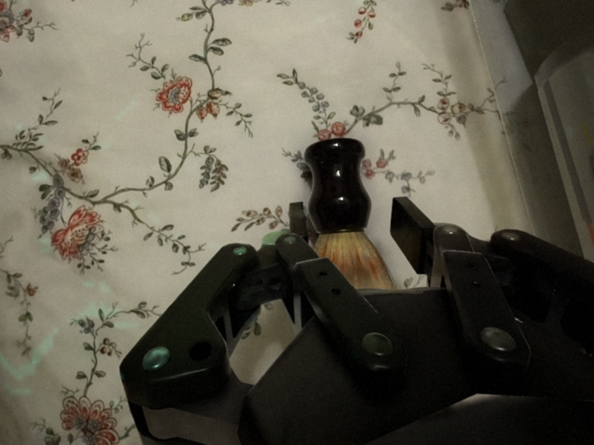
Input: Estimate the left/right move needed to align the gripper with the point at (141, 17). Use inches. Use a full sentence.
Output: Seen from the wrist camera, the point at (141, 17) is offset from the fingertips by 5 inches left.
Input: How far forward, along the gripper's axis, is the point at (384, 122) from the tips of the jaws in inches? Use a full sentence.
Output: To be level with the point at (384, 122), the gripper must still advance 3 inches.
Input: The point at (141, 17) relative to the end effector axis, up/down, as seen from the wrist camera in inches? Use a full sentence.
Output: Aligning the fingers with the point at (141, 17), as seen in the wrist camera, takes a vertical move of 4 inches up.
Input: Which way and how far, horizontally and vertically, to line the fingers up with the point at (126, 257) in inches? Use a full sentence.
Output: Before approaching the point at (126, 257), the arm must first move 5 inches left and 1 inch down.
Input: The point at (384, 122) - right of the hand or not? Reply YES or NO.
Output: YES
